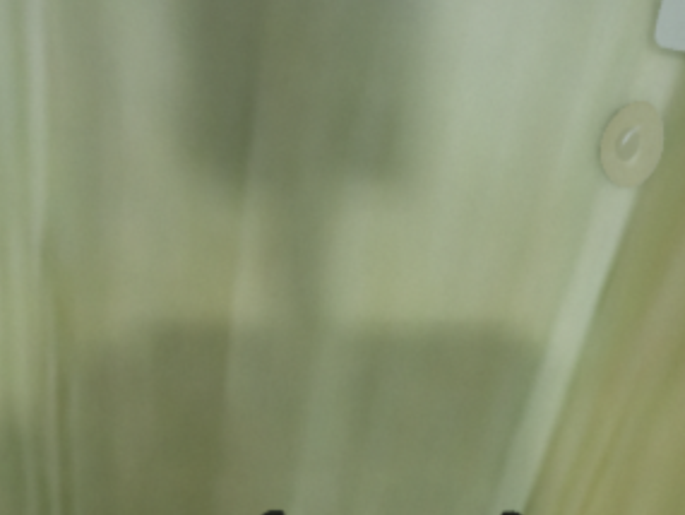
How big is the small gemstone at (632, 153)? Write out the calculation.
Physical span ≈ 1.6 cm
Endpoints: (632, 103), (632, 187)
Span in pixels = 187 - 103 = 84 px
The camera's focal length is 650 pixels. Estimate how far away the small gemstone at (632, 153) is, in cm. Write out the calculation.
Distance = focal length × physical span / span in pixels = 650 × 1.6 / 84 = 12.4 cm
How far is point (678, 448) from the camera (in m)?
0.164
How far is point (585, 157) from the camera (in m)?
0.134
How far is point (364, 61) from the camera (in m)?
0.126
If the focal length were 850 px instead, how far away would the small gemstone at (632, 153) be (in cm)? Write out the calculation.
Distance = focal length × physical span / span in pixels = 850 × 1.6 / 84 = 16.2 cm
